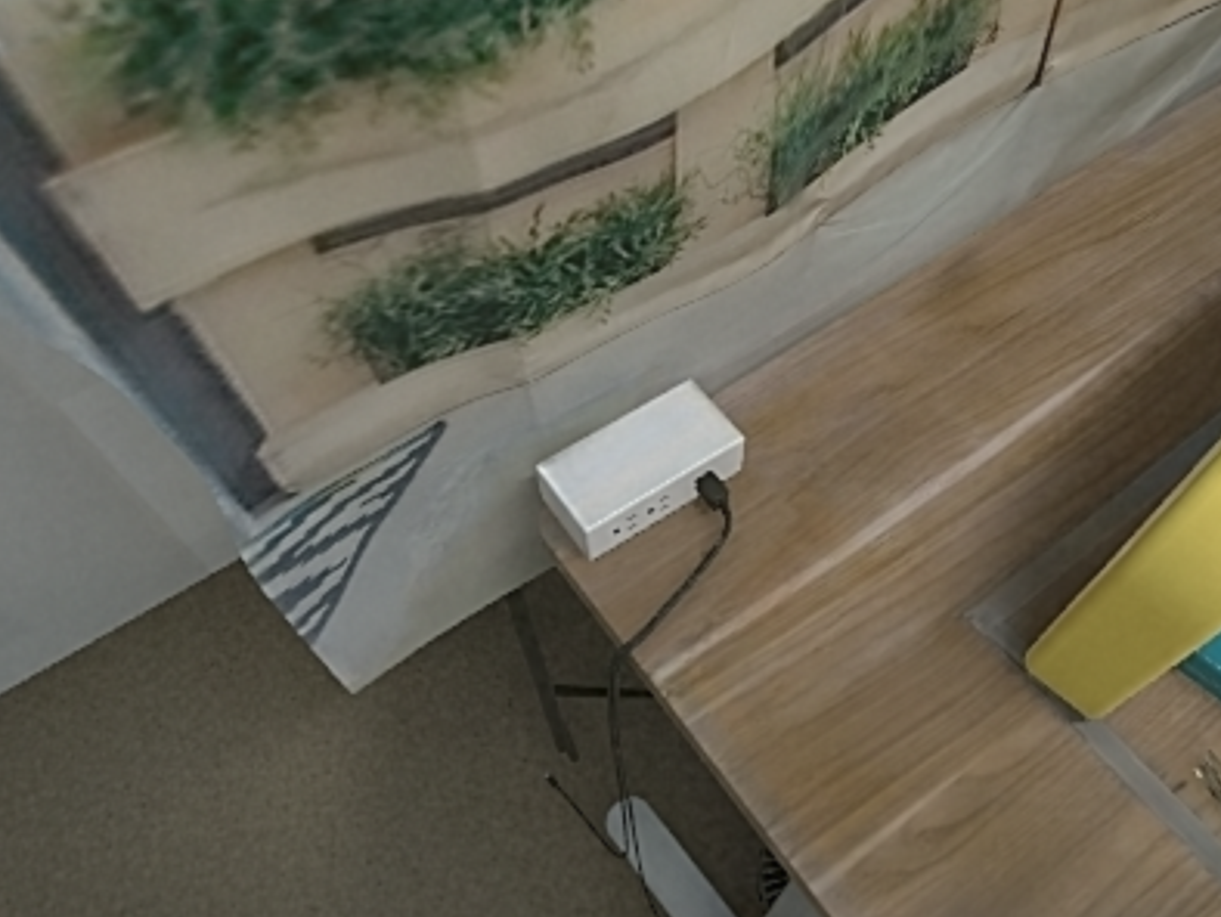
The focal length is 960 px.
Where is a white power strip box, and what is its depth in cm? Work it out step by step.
Pixel: (596, 506)
Endpoints: (558, 517), (724, 415)
Size in pixels = √((724 − 558)² + (517 − 415)²) = 195 px
Actual size ≈ 14.5 cm
Depth = focal length × actual size ÷ size in pixels = 960 × 14.5 ÷ 195 = 71.4 cm
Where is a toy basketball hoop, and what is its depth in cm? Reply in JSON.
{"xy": [1185, 596], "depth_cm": 48.8}
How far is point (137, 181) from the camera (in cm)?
42.3
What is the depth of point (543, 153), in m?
0.500
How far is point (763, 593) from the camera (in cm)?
69.8
